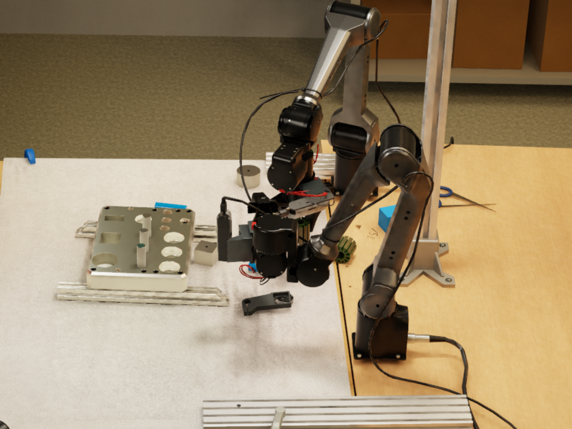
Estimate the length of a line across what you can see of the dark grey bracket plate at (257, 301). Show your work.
Actual size ~ 9.3 cm
Edge pixels: (242, 307), (290, 298)
Size in pixels = sqrt((290 - 242)**2 + (307 - 298)**2) = 49 px
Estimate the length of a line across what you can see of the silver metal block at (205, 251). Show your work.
Actual size ~ 4.8 cm
Edge pixels: (203, 265), (208, 241)
Size in pixels = sqrt((208 - 203)**2 + (265 - 241)**2) = 25 px
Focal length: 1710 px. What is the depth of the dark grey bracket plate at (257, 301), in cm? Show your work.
Distance = focal length * actual size / size in pixels = 1710 * 9.3 / 49 = 324.6 cm
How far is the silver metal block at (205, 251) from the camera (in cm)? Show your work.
Distance = focal length * actual size / size in pixels = 1710 * 4.8 / 25 = 328.3 cm
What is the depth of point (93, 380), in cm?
300.2
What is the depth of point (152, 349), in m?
3.088
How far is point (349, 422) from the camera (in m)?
2.902
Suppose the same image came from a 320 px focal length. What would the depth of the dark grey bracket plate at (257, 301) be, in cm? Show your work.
Distance = focal length * actual size / size in pixels = 320 * 9.3 / 49 = 60.7 cm
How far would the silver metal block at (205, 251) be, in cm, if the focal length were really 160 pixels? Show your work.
Distance = focal length * actual size / size in pixels = 160 * 4.8 / 25 = 30.7 cm
